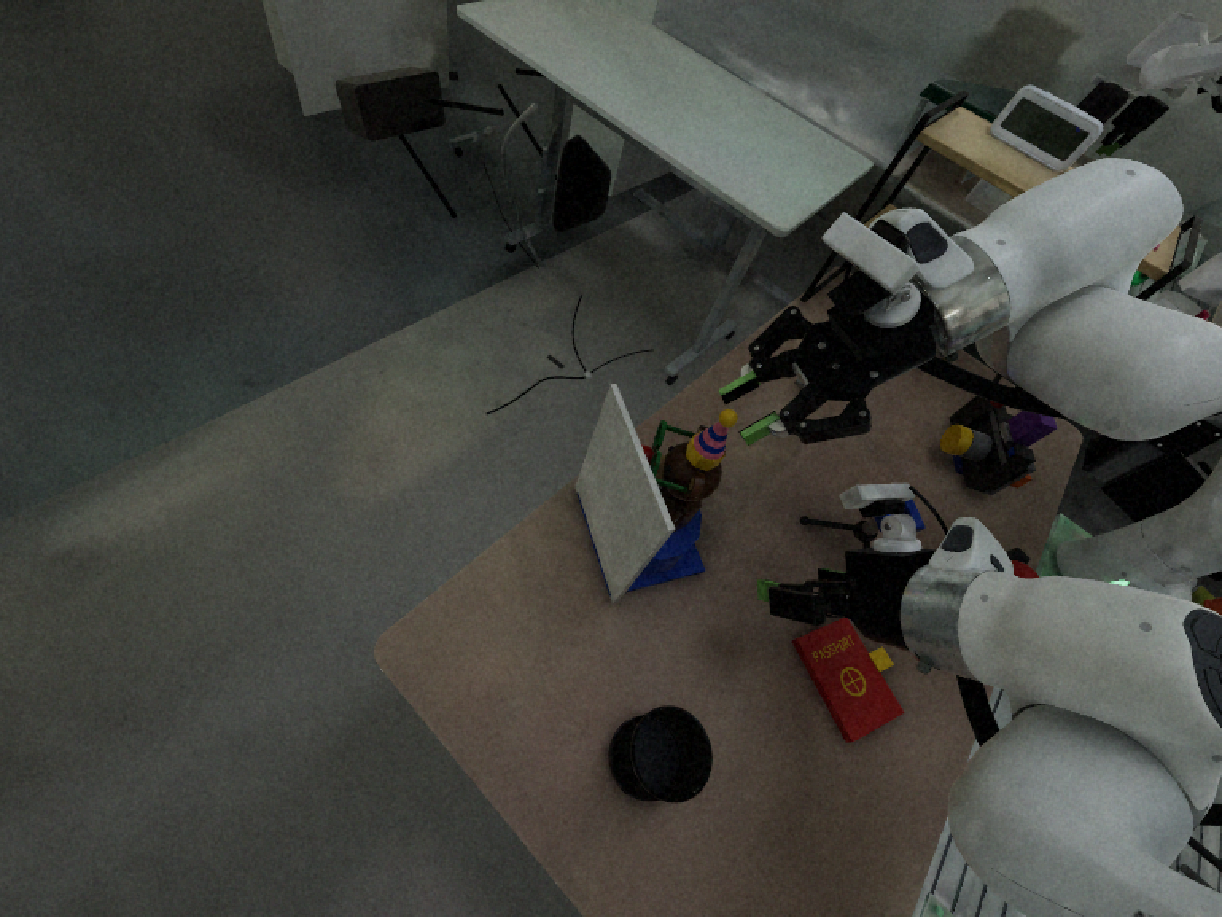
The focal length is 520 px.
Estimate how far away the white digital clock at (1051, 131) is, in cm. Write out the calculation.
Real size ≈ 13.3 cm
Edge pixels: (1005, 106), (1084, 150)
Apparent size = √((1084 - 1005)² + (150 - 106)²) = 90 px
Depth = focal length × real size / apparent size = 520 × 13.3 / 90 = 76.8 cm
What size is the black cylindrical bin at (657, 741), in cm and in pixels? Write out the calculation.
Real size ≈ 8.6 cm
Edge pixels: (660, 706), (660, 800)
Apparent size = 800 - 706 = 94 px
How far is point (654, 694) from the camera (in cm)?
60.1
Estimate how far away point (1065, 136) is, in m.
0.785
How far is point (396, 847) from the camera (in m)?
1.139
